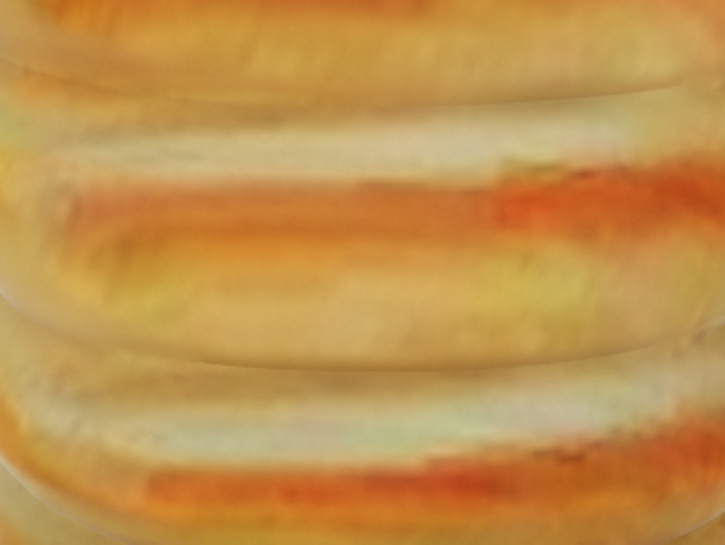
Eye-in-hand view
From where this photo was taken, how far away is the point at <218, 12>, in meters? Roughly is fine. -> Roughly 0.11 m.
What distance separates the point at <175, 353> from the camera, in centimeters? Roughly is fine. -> I'd say 12 cm.
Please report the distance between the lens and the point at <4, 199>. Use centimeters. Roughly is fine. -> Roughly 12 cm from the viewpoint.
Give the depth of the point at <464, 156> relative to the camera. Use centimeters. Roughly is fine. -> 11 cm from the camera.
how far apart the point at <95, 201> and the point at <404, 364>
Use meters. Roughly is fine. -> About 0.02 m apart.
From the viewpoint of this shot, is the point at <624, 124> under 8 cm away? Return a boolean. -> False
